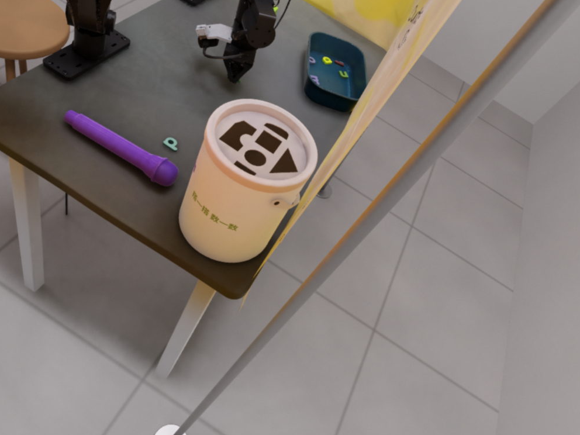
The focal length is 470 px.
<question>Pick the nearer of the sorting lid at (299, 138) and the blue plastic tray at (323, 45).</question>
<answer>the sorting lid</answer>
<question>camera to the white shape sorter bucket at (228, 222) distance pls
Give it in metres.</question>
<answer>about 0.75 metres</answer>
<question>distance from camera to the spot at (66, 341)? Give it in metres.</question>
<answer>about 1.36 metres</answer>
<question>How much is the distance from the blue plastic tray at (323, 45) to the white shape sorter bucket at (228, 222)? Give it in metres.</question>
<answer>about 0.77 metres</answer>
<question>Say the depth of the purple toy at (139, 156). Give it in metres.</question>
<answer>about 0.85 metres</answer>
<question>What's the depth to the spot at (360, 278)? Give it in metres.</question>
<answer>about 1.89 metres</answer>
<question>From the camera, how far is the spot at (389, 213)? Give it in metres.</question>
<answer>about 2.16 metres</answer>
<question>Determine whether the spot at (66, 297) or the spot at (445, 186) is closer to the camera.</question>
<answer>the spot at (66, 297)</answer>
